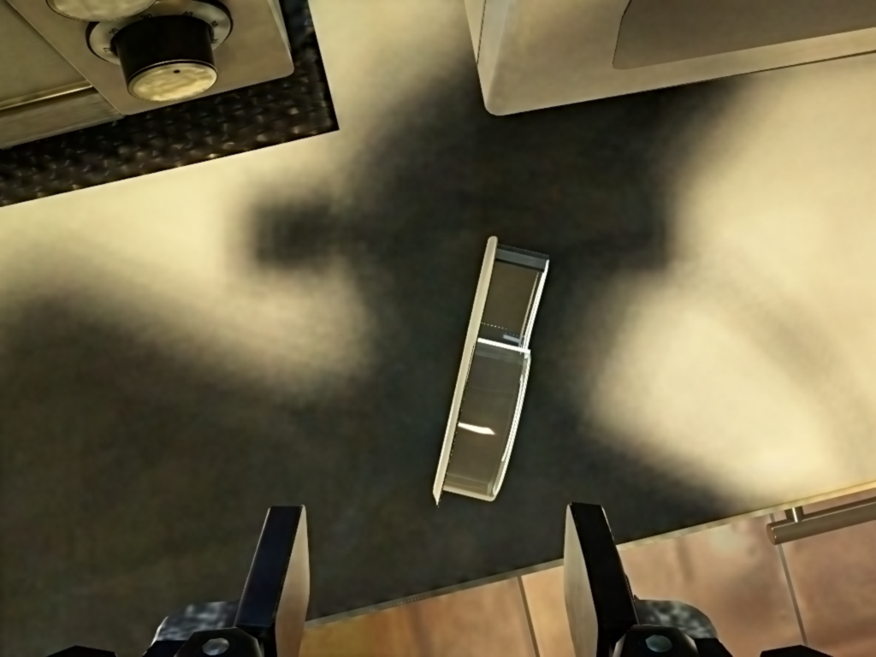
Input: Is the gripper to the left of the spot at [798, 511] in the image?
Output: yes
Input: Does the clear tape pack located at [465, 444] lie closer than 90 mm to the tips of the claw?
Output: no
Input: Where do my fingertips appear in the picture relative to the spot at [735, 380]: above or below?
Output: below
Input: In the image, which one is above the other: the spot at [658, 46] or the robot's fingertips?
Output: the spot at [658, 46]
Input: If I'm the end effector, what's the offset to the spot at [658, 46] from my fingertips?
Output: right by 71 mm, then up by 82 mm, then forward by 157 mm
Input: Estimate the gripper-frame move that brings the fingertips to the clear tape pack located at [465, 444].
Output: right by 9 mm, then down by 45 mm, then forward by 122 mm
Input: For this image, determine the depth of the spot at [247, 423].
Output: 374 mm
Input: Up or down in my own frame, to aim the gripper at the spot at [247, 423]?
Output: down
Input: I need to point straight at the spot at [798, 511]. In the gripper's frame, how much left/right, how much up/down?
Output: right by 195 mm, then down by 168 mm
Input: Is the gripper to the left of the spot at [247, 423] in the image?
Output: no
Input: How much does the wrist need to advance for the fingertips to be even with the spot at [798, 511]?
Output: 275 mm
